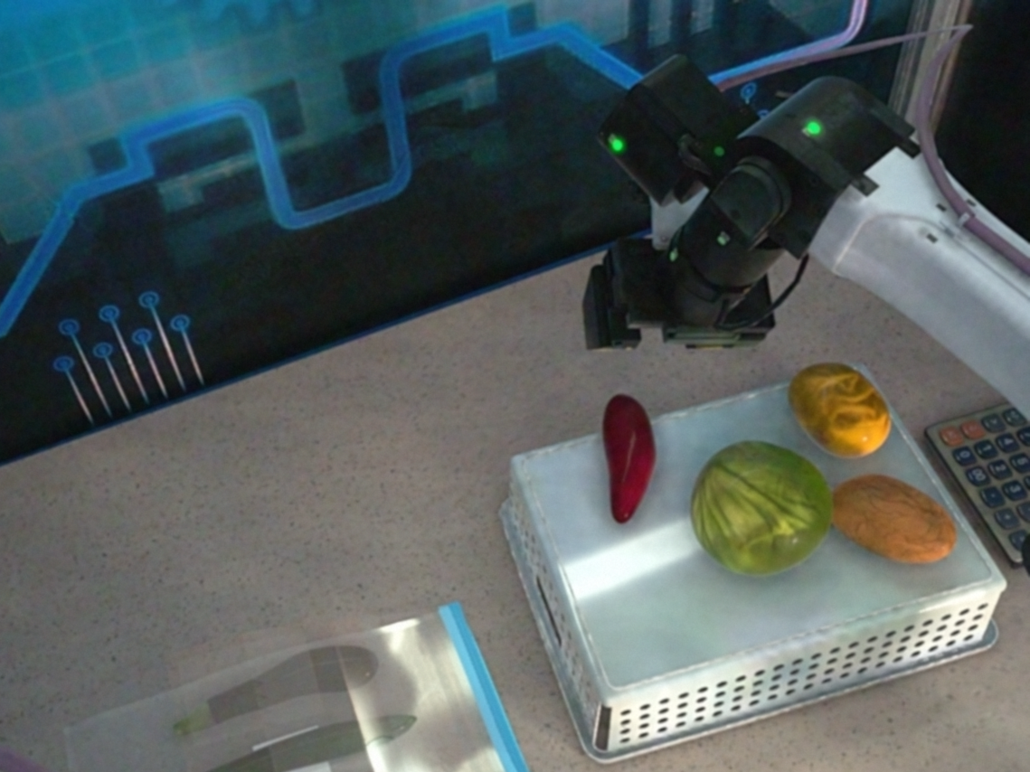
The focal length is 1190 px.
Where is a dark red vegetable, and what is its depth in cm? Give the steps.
Location: (621, 440)
Edge pixels: (605, 460), (656, 454)
Size in pixels = sqrt((656 - 605)^2 + (460 - 454)^2) = 51 px
Physical size: about 3.9 cm
Distance = focal length * physical size / size in pixels = 1190 * 3.9 / 51 = 91.0 cm
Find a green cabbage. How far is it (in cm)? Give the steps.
Location: (732, 511)
Edge pixels: (692, 487), (827, 532)
Size in pixels = sqrt((827 - 692)^2 + (532 - 487)^2) = 142 px
Physical size: about 9.8 cm
Distance = focal length * physical size / size in pixels = 1190 * 9.8 / 142 = 82.1 cm
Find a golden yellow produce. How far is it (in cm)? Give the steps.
Location: (836, 426)
Edge pixels: (800, 370), (877, 448)
Size in pixels = sqrt((877 - 800)^2 + (448 - 370)^2) = 110 px
Physical size: about 8.4 cm
Distance = focal length * physical size / size in pixels = 1190 * 8.4 / 110 = 90.9 cm
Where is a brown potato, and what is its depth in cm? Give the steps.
Location: (870, 522)
Edge pixels: (875, 554), (910, 484)
Size in pixels = sqrt((910 - 875)^2 + (554 - 484)^2) = 78 px
Physical size: about 5.6 cm
Distance = focal length * physical size / size in pixels = 1190 * 5.6 / 78 = 85.4 cm
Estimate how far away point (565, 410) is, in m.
1.10
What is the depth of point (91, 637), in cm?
100.2
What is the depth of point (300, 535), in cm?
104.5
